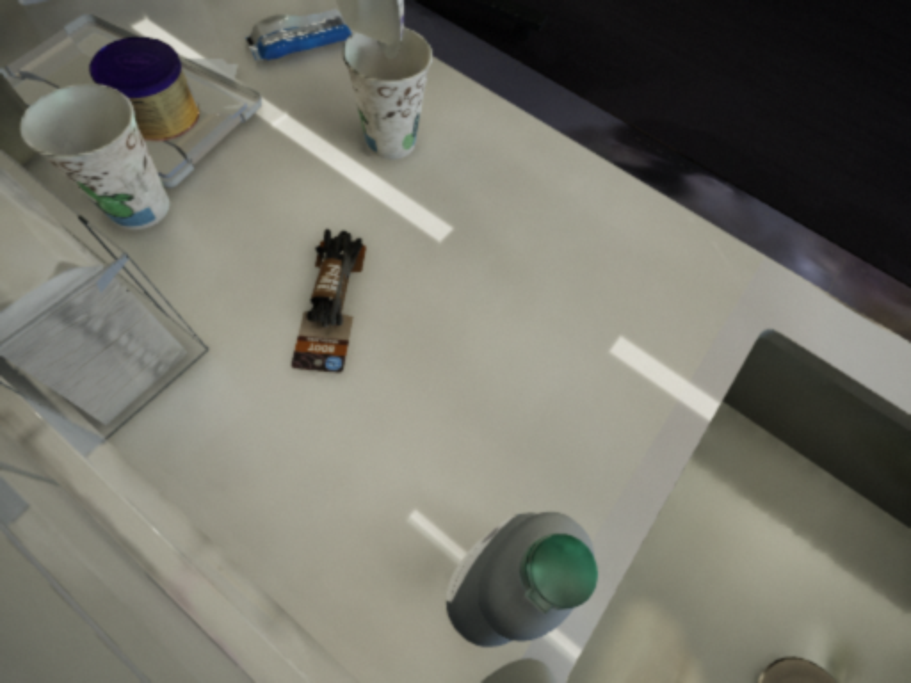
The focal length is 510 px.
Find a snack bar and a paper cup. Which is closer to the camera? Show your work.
Snack bar: pixel (290, 32), depth ≈ 65.7 cm
Paper cup: pixel (392, 134), depth ≈ 56.3 cm
Compare the depths: 56.3 < 65.7
Closer to the camera: paper cup
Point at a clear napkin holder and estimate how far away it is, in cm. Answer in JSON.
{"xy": [84, 377], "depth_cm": 37.7}
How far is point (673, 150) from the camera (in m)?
1.881
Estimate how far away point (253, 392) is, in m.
0.466
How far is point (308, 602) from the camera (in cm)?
39.7
